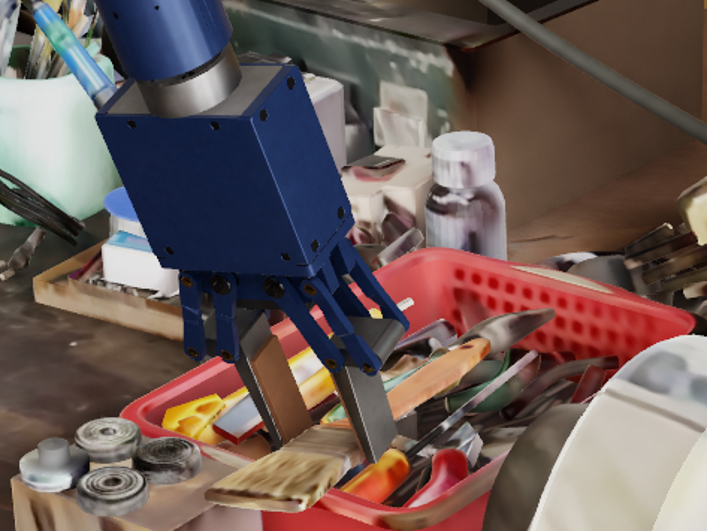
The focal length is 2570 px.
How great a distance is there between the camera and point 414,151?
172.0 centimetres

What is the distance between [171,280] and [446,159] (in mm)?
193

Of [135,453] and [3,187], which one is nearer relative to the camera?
[135,453]

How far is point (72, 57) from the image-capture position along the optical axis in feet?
5.361

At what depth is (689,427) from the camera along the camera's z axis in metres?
1.099

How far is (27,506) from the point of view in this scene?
1298 mm

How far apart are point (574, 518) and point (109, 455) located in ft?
0.995

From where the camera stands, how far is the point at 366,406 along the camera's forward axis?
3.709 ft

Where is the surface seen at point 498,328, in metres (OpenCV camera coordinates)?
(0.082, 0.036, 1.461)

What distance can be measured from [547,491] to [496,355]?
37.7cm

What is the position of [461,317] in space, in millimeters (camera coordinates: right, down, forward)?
(65, 32, 1562)

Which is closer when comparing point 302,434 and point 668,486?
point 668,486

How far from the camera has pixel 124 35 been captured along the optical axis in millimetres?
1027

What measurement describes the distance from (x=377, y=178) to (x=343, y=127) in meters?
0.086

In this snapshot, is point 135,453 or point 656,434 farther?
point 135,453

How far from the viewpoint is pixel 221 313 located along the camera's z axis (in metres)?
1.121

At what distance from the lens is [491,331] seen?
1.459 metres
